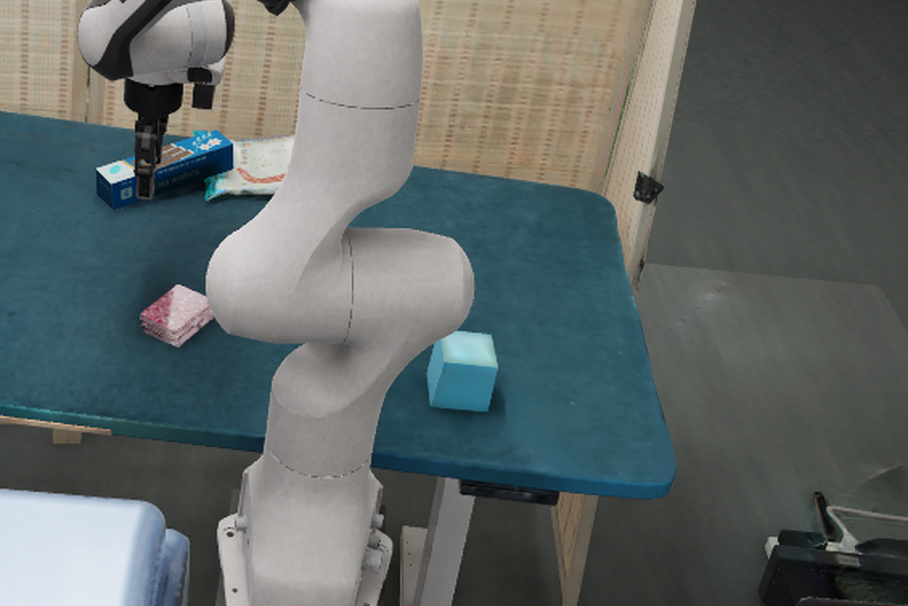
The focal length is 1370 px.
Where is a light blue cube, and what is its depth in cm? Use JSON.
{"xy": [449, 375], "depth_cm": 169.1}
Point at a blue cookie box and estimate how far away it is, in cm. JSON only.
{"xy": [216, 147], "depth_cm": 209.1}
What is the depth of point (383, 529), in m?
1.488
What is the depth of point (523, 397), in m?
1.754
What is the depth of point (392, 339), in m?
1.283
